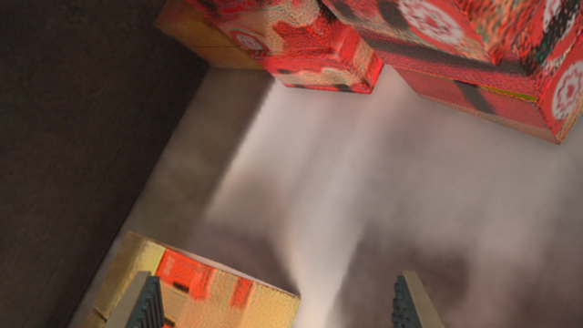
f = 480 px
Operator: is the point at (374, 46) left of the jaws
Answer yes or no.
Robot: no
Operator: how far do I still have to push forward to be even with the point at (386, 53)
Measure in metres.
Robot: Something like 0.195m.
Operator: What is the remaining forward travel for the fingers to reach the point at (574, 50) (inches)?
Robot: Estimated 5.3in.
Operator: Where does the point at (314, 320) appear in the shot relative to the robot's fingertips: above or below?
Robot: In the shot, the point at (314, 320) is below the robot's fingertips.
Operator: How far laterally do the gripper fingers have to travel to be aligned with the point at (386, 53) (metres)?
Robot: Probably 0.070m right.
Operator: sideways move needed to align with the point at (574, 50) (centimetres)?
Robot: Should be 16.4cm right.
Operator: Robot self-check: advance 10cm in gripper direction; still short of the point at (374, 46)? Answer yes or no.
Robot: yes
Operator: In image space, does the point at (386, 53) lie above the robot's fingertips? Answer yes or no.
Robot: Yes.
